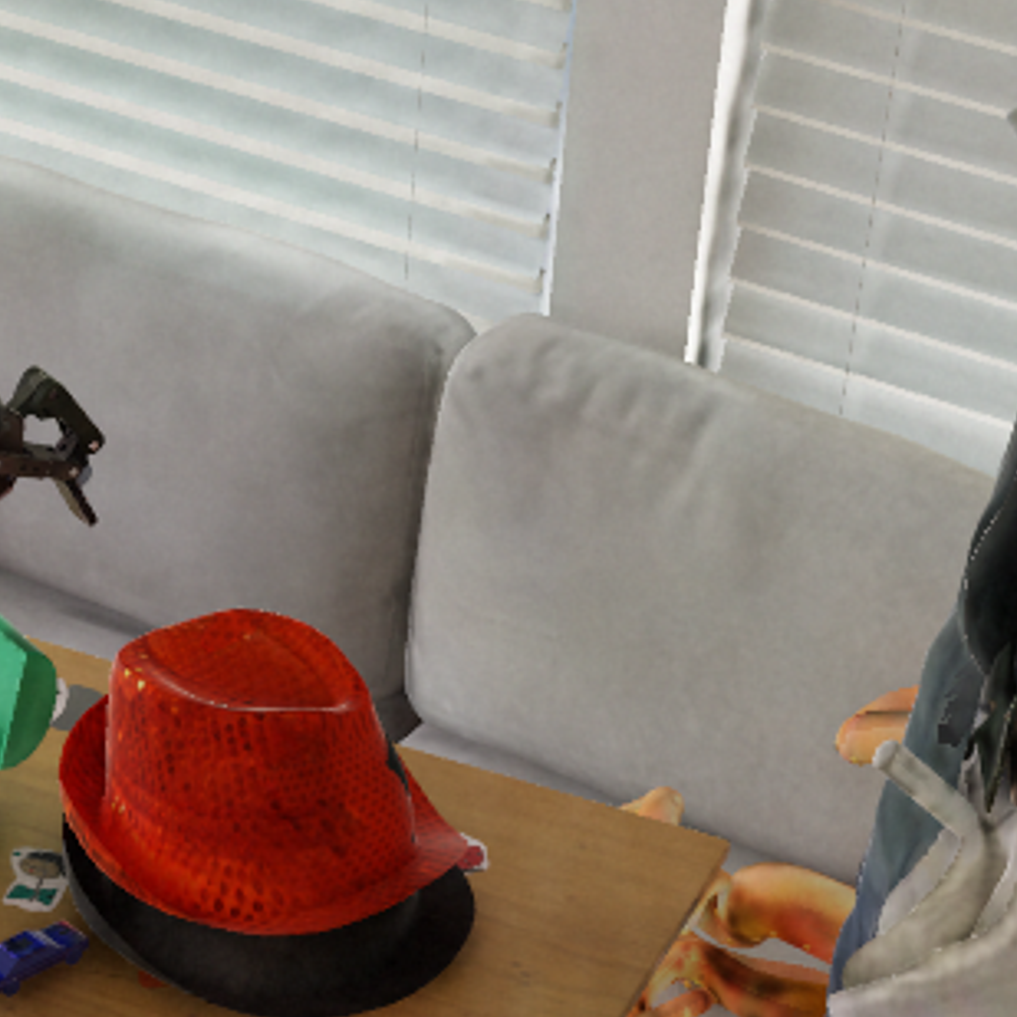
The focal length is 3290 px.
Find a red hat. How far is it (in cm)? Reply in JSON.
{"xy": [156, 775], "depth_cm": 182.0}
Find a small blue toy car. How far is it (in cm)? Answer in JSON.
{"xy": [44, 942], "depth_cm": 181.9}
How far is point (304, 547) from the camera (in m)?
3.02
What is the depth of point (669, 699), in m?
2.88
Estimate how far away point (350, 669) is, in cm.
185.0
